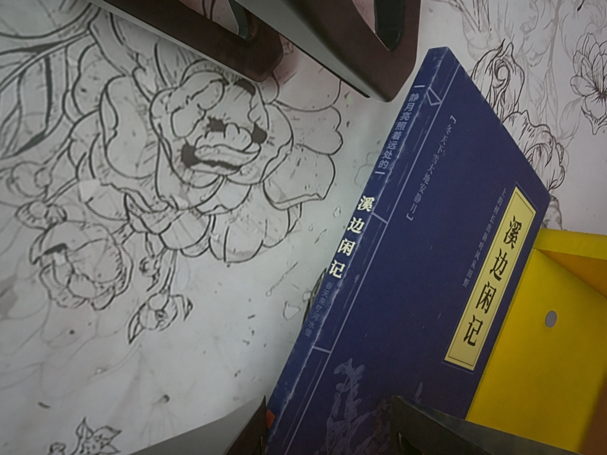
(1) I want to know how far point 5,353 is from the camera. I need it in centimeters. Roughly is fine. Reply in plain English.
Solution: The image puts point 5,353 at a depth of 13 cm.
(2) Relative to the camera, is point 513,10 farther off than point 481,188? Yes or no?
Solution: Yes
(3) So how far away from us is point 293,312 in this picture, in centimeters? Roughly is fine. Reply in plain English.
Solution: Looking through the camera, point 293,312 is about 18 cm away.
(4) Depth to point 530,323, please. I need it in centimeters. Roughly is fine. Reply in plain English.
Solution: Point 530,323 has a depth from the camera of 23 cm.
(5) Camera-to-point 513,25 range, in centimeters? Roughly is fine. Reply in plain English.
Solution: The depth of point 513,25 is 21 cm.
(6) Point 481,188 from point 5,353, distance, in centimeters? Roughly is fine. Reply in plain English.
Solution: The real-world distance between point 481,188 and point 5,353 is approximately 19 cm.
